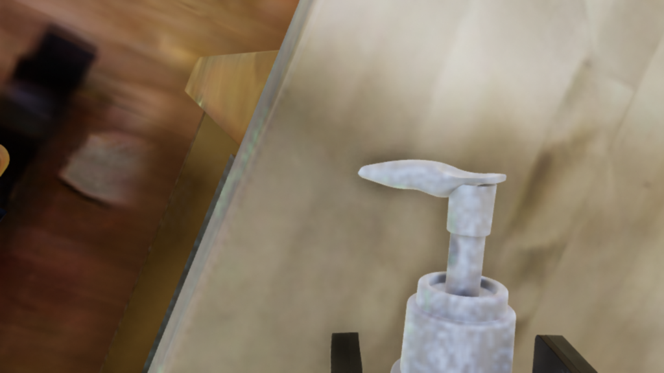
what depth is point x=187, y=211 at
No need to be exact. Close to 81 cm.
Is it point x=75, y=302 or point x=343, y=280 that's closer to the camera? Looks like point x=343, y=280.
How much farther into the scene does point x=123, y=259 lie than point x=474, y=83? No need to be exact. It's 86 cm deeper.
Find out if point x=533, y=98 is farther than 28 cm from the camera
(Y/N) N
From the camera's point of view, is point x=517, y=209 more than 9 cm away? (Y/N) Y
